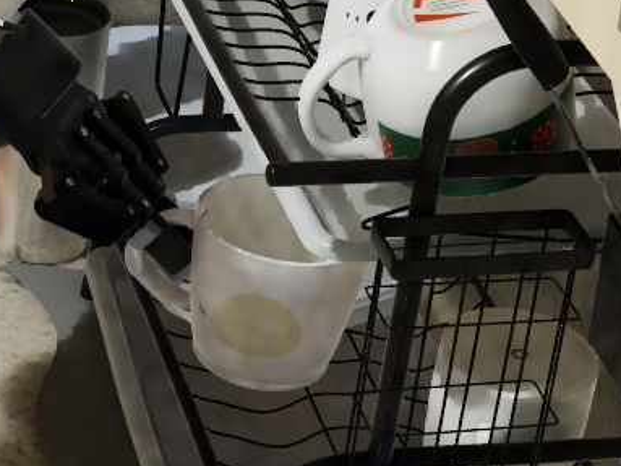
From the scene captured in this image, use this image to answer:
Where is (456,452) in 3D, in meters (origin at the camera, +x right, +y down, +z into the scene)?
(0.082, 0.123, 1.397)

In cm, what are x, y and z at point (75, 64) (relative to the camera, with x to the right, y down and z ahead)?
(-13.8, -9.9, 146.3)

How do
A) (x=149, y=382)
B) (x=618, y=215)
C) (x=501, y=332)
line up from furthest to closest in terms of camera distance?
(x=149, y=382) > (x=501, y=332) > (x=618, y=215)

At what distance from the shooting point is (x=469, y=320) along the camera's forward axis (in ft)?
4.93

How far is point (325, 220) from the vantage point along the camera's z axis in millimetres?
1393

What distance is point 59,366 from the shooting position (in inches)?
66.63

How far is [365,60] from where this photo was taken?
53.13 inches

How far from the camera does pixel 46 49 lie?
1.45 metres

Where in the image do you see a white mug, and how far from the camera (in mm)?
[284, 309], 1451 mm

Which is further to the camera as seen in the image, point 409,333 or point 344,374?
point 344,374

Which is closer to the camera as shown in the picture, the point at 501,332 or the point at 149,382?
the point at 501,332

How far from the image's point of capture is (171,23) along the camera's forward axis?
2.14 metres

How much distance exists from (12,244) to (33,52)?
0.39 meters

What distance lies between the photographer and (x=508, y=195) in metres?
1.44

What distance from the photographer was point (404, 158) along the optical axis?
4.292 feet

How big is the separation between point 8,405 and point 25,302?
0.423ft

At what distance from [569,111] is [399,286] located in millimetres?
139

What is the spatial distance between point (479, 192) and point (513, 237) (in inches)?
1.27
